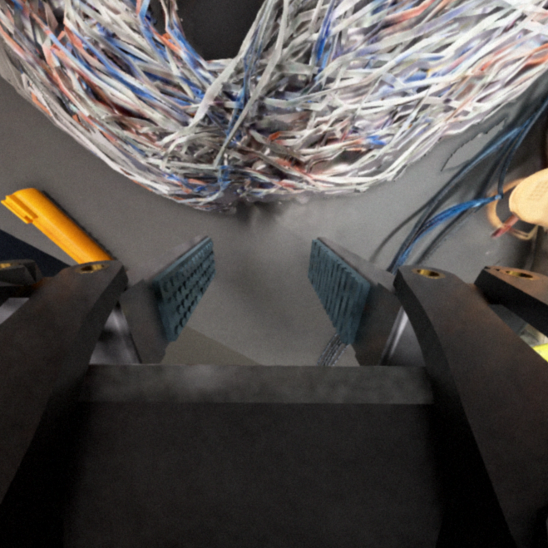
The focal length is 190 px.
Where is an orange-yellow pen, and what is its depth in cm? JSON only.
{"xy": [35, 212], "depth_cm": 15.1}
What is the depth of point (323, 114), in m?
0.096
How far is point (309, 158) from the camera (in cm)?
10.7
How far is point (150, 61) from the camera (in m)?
0.087
